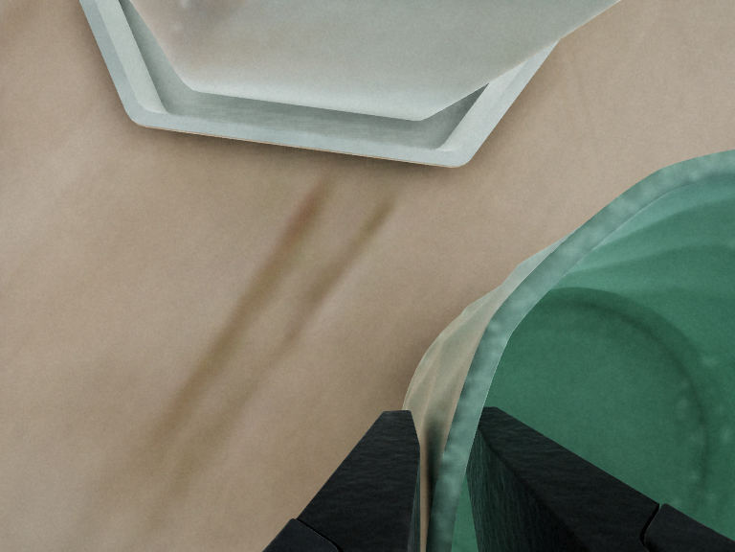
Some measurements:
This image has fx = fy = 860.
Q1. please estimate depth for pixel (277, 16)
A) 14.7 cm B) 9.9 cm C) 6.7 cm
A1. B

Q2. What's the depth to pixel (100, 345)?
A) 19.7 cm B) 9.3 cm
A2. A

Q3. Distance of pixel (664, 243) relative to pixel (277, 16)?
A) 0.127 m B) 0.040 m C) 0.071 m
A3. C

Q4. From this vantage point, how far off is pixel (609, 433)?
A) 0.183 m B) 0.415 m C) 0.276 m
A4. A

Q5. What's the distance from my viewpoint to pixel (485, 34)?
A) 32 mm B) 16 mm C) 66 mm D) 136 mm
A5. D

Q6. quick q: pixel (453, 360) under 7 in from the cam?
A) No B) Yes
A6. B

